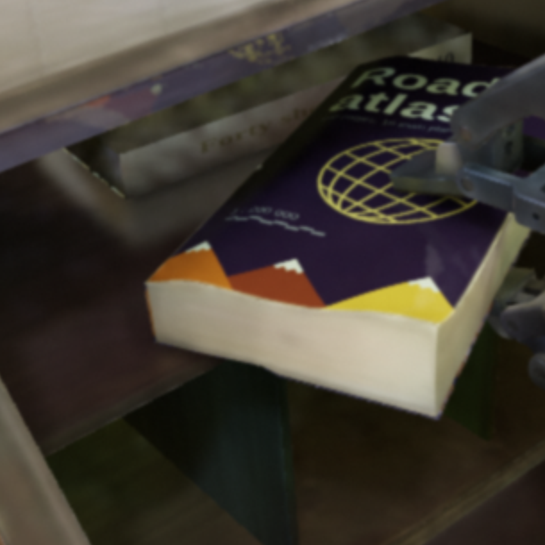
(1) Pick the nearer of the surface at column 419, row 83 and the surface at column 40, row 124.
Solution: surface at column 40, row 124
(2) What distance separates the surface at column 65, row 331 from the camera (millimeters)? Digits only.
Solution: 398
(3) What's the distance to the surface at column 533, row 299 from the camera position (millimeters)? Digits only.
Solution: 383
